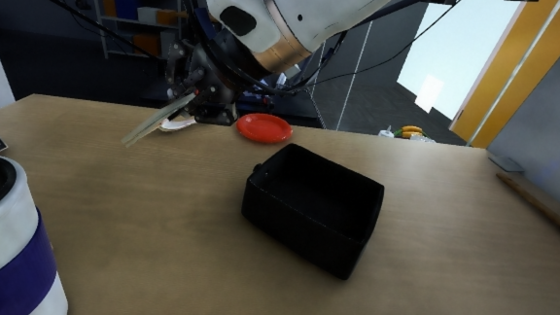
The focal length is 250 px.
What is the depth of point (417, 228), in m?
0.390
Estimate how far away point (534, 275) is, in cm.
34.4
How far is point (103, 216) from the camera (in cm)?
33.2
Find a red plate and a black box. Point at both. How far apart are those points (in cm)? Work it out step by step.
Red plate: pixel (280, 131), depth ≈ 59.7 cm
Black box: pixel (333, 201), depth ≈ 41.2 cm
Gap in the image plane ≈ 14.3 cm
Depth gap = 59.7 - 41.2 = 18.5 cm
Total distance = sqrt(gap in the image plane^2 + depth gap^2) = sqrt(14.3^2 + 18.5^2) = 23.4 cm
